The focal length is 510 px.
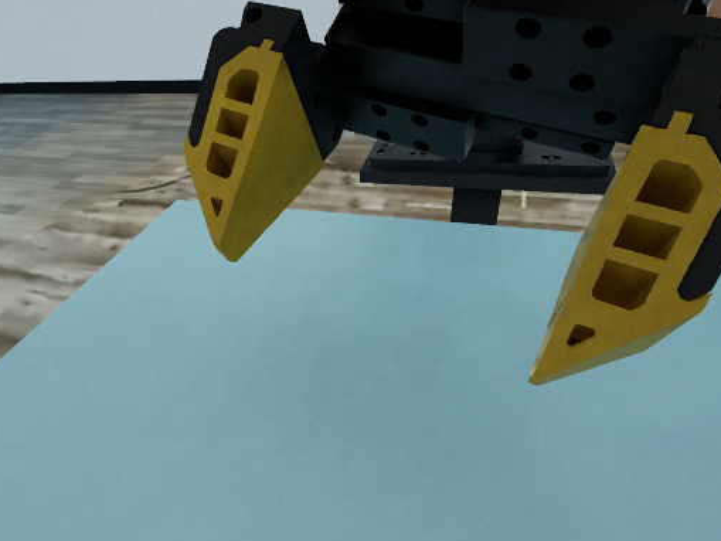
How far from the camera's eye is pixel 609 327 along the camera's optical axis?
0.413 feet

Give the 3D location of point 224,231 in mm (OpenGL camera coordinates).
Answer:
(-44, 13, -158)

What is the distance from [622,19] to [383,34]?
0.241ft

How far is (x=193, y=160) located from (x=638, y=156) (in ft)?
0.399

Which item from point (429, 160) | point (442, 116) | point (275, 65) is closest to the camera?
point (275, 65)

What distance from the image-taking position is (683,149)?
0.408ft

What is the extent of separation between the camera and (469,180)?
47.0 centimetres

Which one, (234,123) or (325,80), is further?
(325,80)

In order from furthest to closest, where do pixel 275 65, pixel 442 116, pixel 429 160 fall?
1. pixel 429 160
2. pixel 442 116
3. pixel 275 65

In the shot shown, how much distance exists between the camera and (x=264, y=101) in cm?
15.5

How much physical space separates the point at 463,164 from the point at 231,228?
342 millimetres

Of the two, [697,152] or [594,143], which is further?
[594,143]

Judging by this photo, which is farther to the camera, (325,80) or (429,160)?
(429,160)

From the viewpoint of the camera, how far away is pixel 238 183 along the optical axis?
0.157 metres

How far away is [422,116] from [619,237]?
8.7cm

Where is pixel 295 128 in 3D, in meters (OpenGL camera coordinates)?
(-0.024, 0.048, -0.176)

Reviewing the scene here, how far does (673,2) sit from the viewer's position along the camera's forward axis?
0.132 metres

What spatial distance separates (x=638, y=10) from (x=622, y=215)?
4.8cm

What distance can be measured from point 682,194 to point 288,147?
0.364ft

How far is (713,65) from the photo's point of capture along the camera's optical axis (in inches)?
4.88

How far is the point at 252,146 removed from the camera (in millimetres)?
156

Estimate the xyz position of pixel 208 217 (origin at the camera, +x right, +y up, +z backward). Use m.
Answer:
(-0.050, 0.017, -0.160)

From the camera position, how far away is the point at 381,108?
20.0 centimetres
